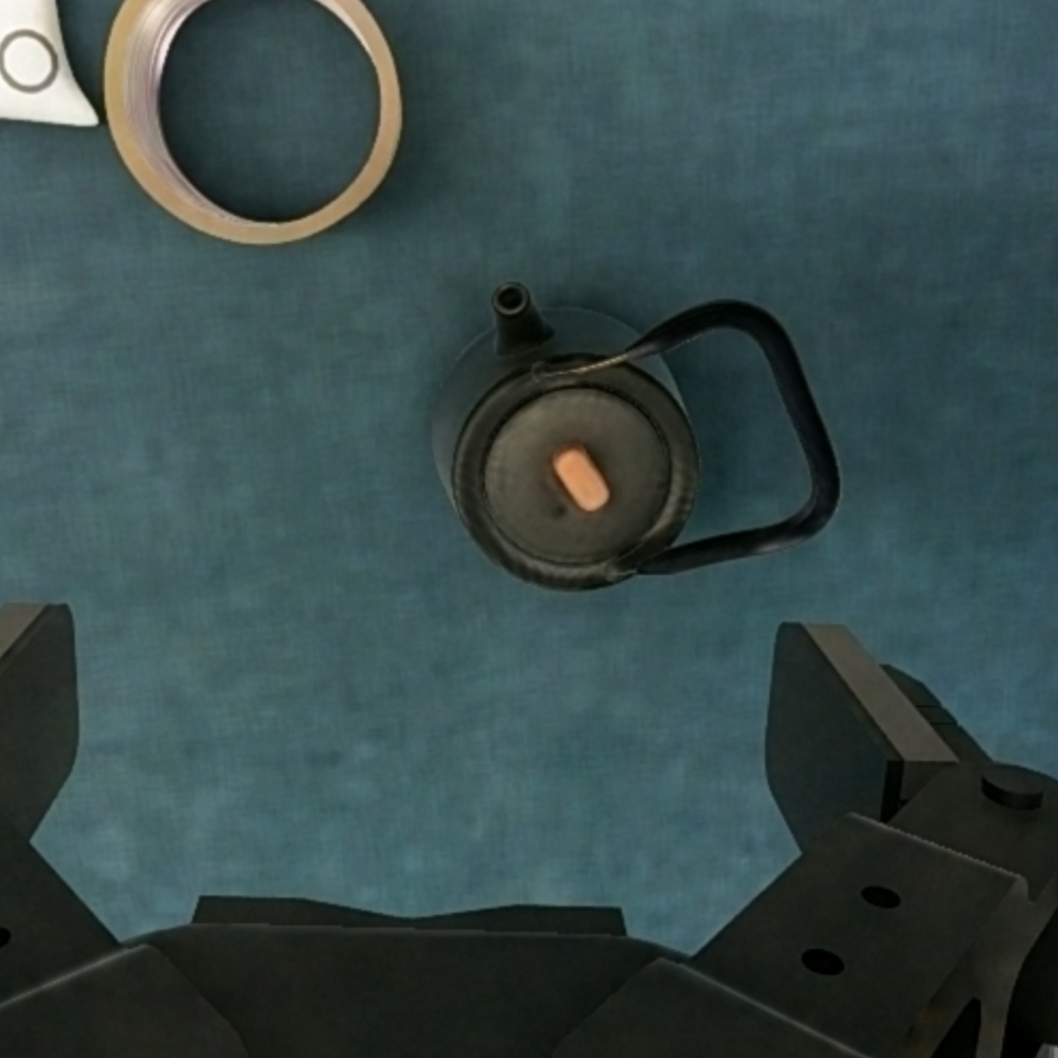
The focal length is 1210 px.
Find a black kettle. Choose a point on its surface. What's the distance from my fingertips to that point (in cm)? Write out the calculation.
Where the fingertips would meet: pixel (423, 665), depth ≈ 15.5 cm
Black kettle: pixel (524, 360), depth ≈ 38.1 cm
Forward = object depth - fingertip depth = 38.1 - 15.5 = 22.6 cm
Right of the fingertips ≈ 3.1 cm
Down from the fingertips ≈ -5.9 cm
Distance = sqrt(forward^2 + right^2 + down^2) = sqrt(22.6^2 + 3.1^2 + (-5.9)^2) = 23.6 cm
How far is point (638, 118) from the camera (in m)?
0.420
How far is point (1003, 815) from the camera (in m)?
0.099
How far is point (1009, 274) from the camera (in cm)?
43.4
